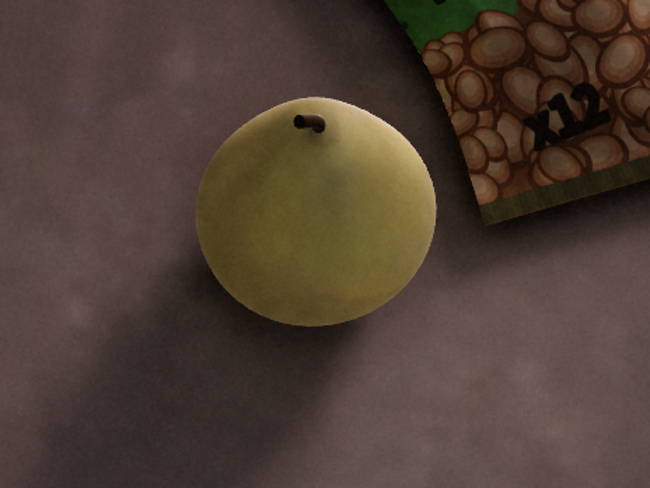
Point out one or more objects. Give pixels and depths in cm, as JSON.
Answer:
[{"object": "yellow pear", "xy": [336, 226], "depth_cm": 102.9}]

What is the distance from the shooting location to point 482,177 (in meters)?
1.096

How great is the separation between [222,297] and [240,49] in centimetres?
9.1

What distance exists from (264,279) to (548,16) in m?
0.143

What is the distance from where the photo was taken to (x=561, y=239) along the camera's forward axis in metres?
1.101

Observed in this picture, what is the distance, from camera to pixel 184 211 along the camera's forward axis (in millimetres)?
1095

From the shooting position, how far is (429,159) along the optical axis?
111.0 cm

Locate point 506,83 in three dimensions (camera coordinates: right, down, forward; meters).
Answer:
(0.059, -0.052, 1.103)

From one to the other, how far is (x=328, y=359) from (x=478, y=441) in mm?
54

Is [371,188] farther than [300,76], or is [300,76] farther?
[300,76]

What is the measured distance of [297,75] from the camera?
1.121 metres

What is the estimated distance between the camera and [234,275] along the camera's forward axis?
1.043m

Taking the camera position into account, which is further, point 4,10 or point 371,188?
point 4,10

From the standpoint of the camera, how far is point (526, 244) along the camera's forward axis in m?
1.099

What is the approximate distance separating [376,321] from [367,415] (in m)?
0.033

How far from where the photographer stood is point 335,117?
40.52 inches

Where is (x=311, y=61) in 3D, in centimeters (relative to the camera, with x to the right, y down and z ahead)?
(-0.4, -6.0, 112.3)
